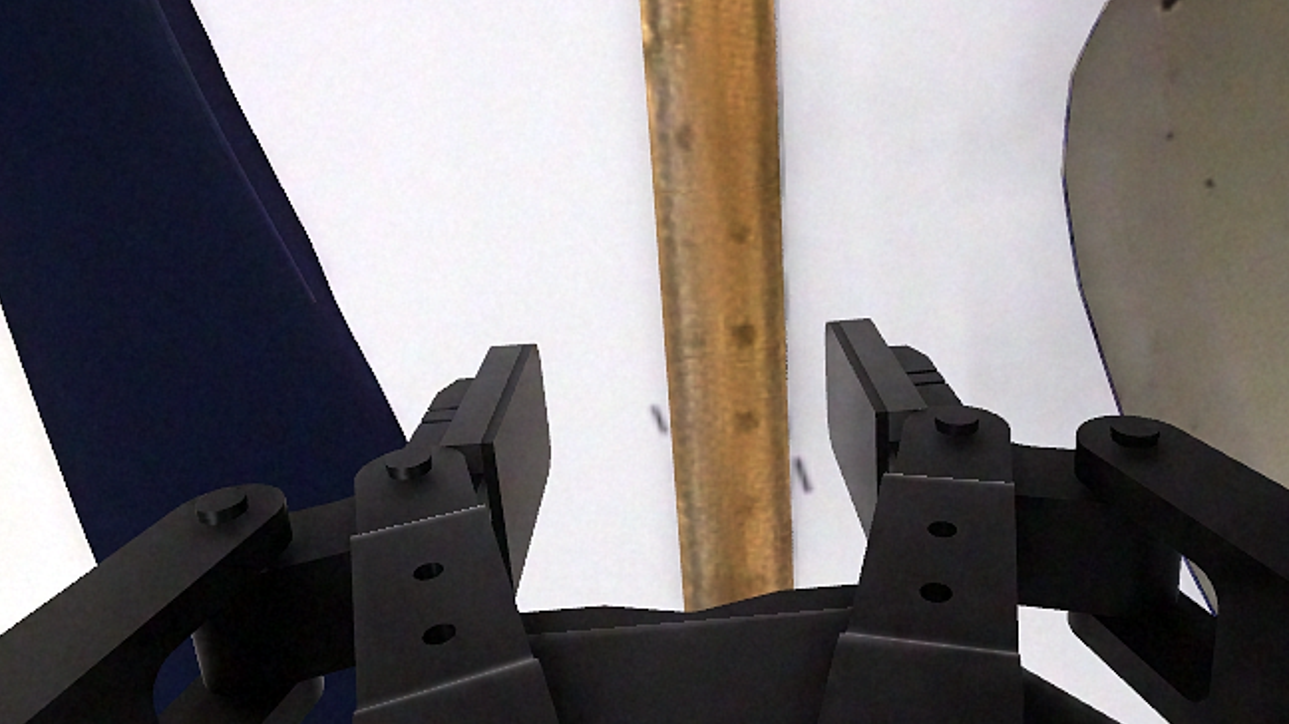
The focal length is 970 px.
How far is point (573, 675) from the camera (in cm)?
7.7
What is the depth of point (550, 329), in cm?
24.9
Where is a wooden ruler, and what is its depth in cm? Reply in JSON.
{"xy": [709, 227], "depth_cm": 23.8}
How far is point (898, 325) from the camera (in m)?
0.253
